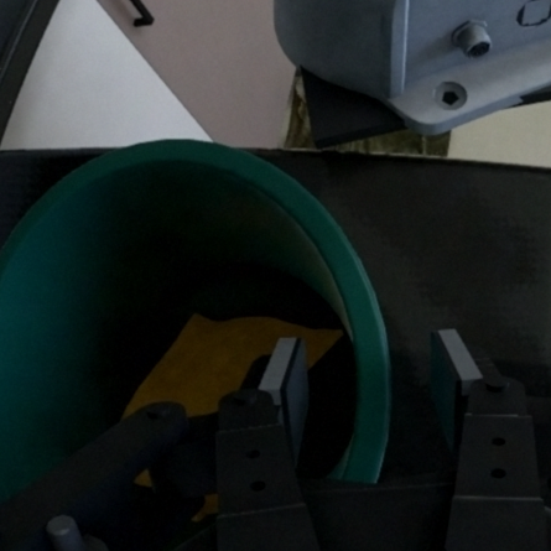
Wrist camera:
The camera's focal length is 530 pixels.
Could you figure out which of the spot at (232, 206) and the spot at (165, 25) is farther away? The spot at (165, 25)
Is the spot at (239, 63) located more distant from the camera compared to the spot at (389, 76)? Yes
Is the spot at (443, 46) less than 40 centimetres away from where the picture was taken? Yes
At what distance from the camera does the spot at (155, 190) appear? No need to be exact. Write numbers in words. Twenty centimetres
